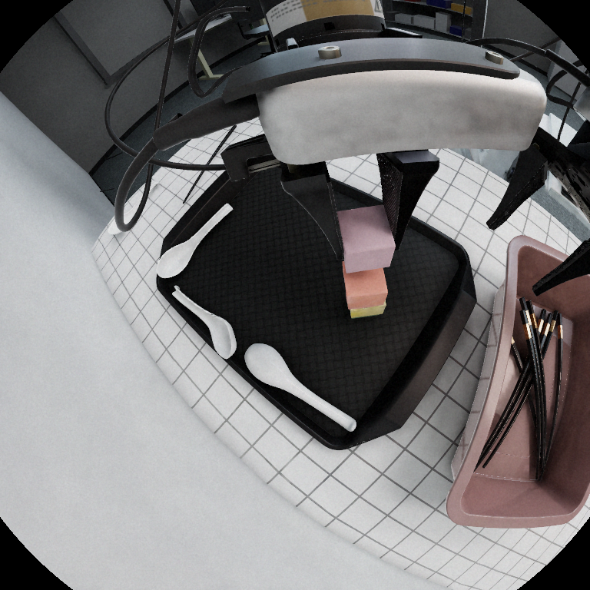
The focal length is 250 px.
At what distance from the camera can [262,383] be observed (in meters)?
0.291

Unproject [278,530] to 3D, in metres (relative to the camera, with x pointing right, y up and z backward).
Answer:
(-0.017, -0.237, -0.178)

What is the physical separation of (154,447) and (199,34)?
317 millimetres

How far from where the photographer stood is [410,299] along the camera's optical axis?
0.289m

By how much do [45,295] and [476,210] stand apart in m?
0.617

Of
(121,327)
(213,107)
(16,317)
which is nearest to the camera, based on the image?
(213,107)

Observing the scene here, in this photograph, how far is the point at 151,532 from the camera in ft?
0.322

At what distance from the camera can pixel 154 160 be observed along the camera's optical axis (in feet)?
0.442

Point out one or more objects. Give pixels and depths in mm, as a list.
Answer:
- pink cube (362,242): 157 mm
- white spoon (176,260): 380 mm

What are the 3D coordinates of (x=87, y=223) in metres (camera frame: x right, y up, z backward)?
(-0.695, 0.237, -0.628)

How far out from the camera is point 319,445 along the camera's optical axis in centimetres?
26.1

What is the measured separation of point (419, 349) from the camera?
25.4 cm

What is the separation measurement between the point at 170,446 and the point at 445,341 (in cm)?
30.8

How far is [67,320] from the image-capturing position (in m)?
0.226

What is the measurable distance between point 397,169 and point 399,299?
0.207m

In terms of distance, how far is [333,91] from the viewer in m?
0.042

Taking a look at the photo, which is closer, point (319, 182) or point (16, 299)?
point (319, 182)

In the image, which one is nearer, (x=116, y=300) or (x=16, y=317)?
(x=16, y=317)
